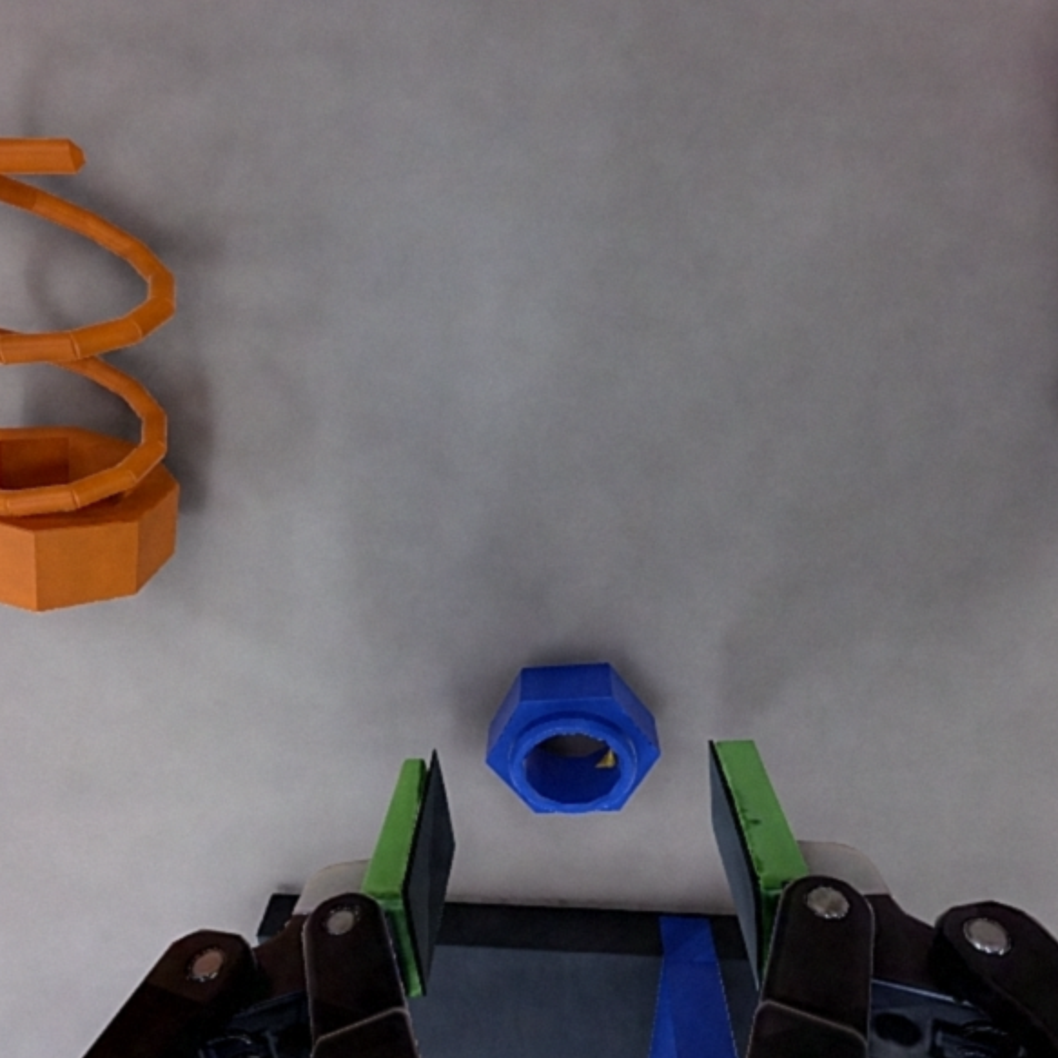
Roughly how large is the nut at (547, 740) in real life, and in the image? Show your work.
True size: about 3.8 cm
Endpoints: (486, 744), (656, 734)
Apparent size = sqrt((656 - 486)^2 + (744 - 734)^2) = 170 px
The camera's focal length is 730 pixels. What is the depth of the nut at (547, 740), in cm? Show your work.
Depth = focal length * true size / apparent size = 730 * 3.8 / 170 = 16.3 cm
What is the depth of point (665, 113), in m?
0.113
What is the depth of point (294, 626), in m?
0.165
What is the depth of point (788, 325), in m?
0.127
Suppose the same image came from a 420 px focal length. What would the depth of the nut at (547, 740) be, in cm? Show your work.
Depth = focal length * true size / apparent size = 420 * 3.8 / 170 = 9.4 cm
